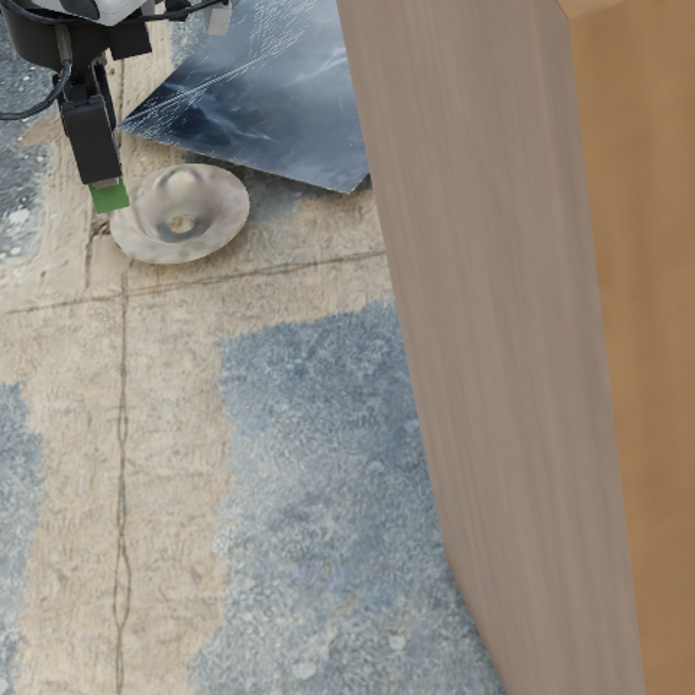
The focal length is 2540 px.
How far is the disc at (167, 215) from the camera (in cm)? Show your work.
Actual size ≈ 9.9 cm
Opposite edges: (110, 227), (248, 199)
Size in pixels = √((248 - 110)² + (227 - 199)²) = 141 px
Depth = focal length · actual size / size in pixels = 2540 · 9.9 / 141 = 178.3 cm
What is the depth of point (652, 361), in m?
0.893
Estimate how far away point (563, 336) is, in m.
0.949
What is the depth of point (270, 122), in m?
1.845
